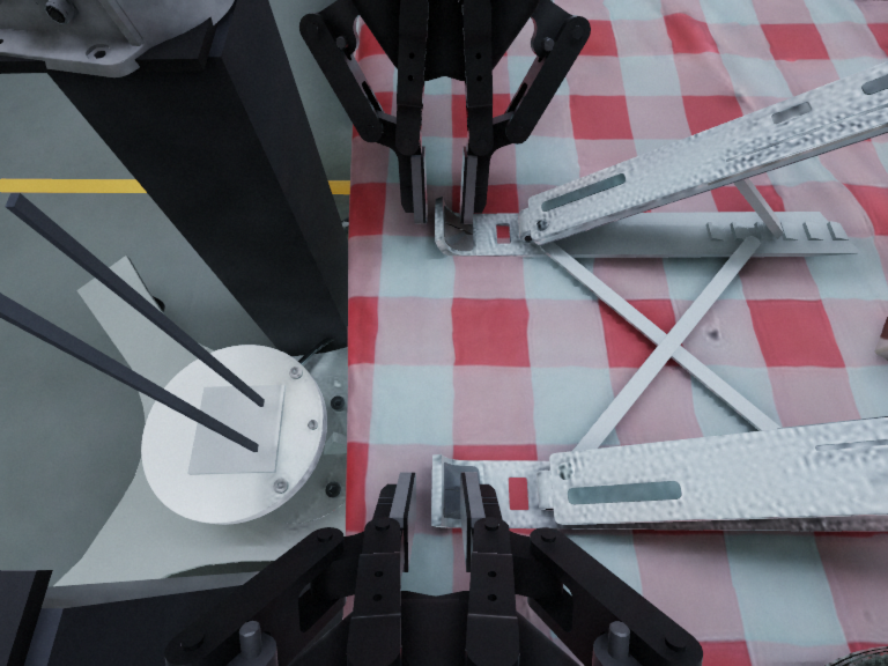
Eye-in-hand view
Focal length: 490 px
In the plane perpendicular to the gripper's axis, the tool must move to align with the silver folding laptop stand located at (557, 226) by 6 cm to the right and 11 cm up.
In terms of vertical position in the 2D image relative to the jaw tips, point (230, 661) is further down.
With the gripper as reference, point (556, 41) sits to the right.
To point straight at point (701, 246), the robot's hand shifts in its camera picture up.
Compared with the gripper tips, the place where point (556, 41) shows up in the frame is higher.
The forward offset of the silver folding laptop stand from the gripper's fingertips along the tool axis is 8 cm.
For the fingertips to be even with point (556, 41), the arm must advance 5 cm.
